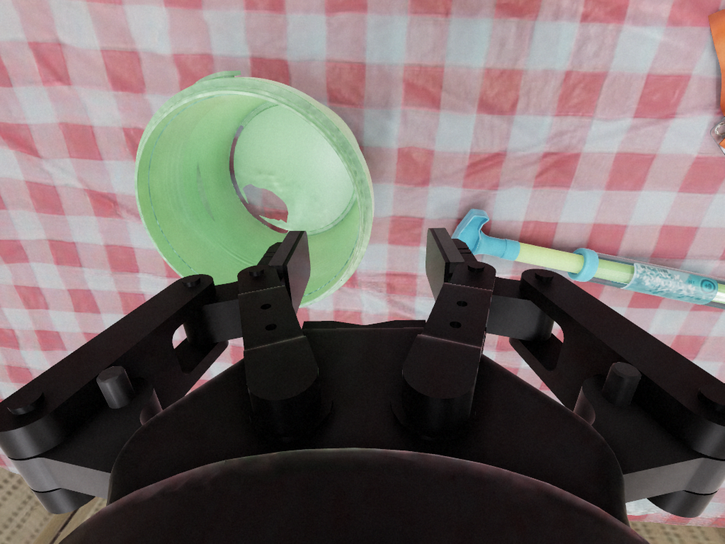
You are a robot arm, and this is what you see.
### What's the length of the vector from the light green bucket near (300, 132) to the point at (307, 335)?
About 25.7 centimeters.

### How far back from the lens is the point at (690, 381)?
About 6.6 centimeters.

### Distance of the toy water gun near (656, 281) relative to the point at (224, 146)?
About 39.5 centimeters.

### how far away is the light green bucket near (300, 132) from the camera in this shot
About 30.0 centimeters.

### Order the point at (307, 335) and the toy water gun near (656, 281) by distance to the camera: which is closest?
The point at (307, 335).

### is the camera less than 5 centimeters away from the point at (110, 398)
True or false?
False.

